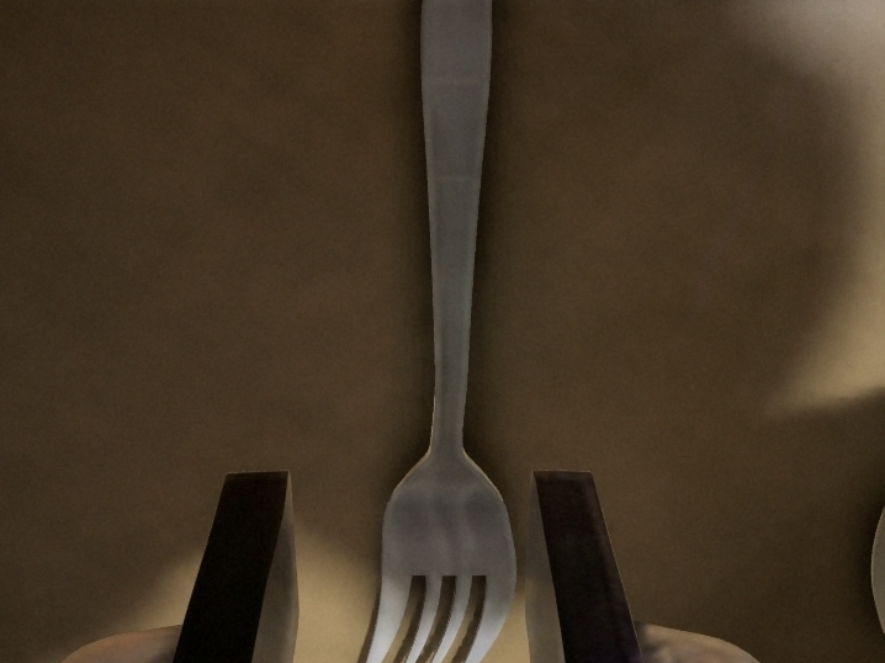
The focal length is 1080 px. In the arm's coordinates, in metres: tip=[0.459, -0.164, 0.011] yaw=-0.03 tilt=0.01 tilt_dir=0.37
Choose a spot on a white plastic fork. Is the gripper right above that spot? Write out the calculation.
White plastic fork: pixel (439, 505)
Going straight down, the gripper lands at: (405, 328)
Error right in the image ≈ 0.007 m
Error up in the image ≈ -0.035 m
Image right, in the arm's axes = (cos(yaw), sin(yaw)) = (cos(-0.03), sin(-0.03)) = (1.000, -0.030)
Image up, in the arm's axes = (-sin(yaw), cos(yaw)) = (0.030, 1.000)
Move = error right × image right + error up × image up = 0.007 × (1.000, -0.030) + (-0.035) × (0.030, 1.000) = (0.006, -0.035) m
Goal = tip + move = (0.459, -0.164) + (0.006, -0.035) = (0.465, -0.199) m
Distance to move = √(0.006² + (-0.035)²) = 0.036 m
Lined up (within 0.02 m)? 0.036 ≥ 0.02, so no
